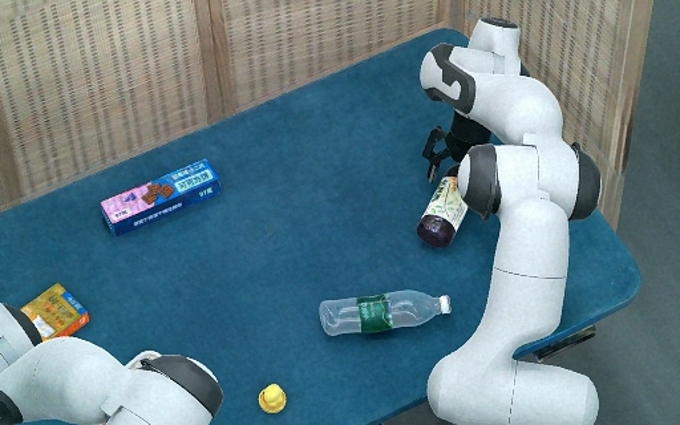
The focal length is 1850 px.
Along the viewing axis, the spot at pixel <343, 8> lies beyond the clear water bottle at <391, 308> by 2 feet.
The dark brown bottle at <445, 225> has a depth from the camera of 11 feet.
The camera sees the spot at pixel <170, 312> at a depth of 11 feet.
